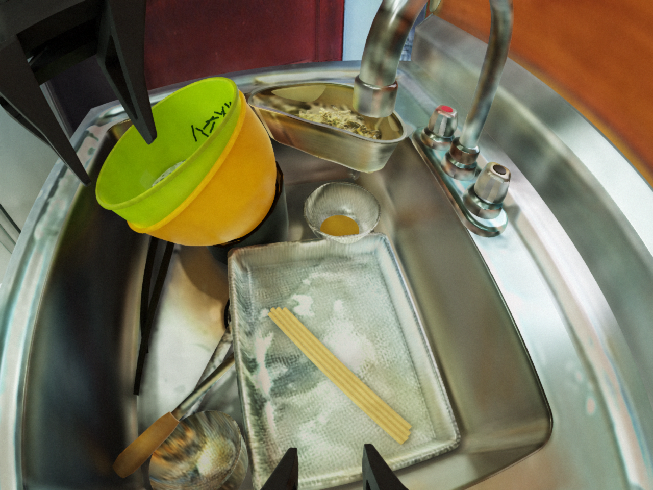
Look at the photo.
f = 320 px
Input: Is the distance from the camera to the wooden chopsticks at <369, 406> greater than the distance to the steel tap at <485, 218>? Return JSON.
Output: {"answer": true}
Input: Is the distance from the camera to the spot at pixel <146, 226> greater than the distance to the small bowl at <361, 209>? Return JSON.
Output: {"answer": false}
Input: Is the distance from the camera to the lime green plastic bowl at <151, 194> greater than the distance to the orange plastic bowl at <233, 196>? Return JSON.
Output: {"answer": false}
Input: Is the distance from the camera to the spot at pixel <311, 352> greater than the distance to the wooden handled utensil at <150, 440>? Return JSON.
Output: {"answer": true}
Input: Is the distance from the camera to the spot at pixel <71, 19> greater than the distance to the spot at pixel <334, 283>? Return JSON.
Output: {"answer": false}
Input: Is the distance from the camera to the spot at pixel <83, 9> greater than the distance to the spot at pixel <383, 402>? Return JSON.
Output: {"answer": false}
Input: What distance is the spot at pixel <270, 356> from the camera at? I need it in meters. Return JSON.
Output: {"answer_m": 0.356}
